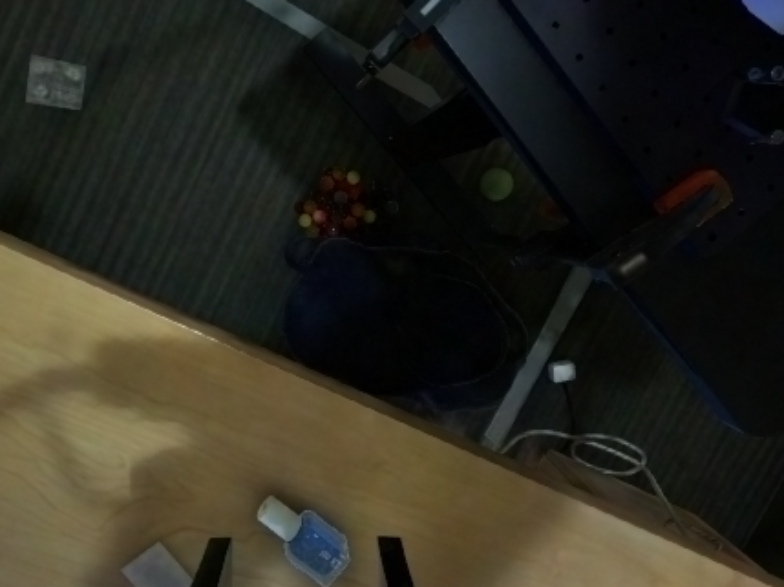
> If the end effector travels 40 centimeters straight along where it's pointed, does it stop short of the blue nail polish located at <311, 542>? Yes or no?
no
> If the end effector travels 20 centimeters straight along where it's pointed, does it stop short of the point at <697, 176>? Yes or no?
no
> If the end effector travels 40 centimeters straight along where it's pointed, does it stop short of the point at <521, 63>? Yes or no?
no
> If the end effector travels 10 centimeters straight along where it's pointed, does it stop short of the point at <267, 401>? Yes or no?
yes
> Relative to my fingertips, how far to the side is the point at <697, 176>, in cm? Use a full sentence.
Lining my fingers up with the point at <697, 176> takes a sideways move of 25.2 centimeters to the right.
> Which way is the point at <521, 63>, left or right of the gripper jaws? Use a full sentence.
With respect to the fingers, the point at <521, 63> is located on the right.
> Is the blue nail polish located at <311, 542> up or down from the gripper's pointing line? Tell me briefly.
The gripper should go down.
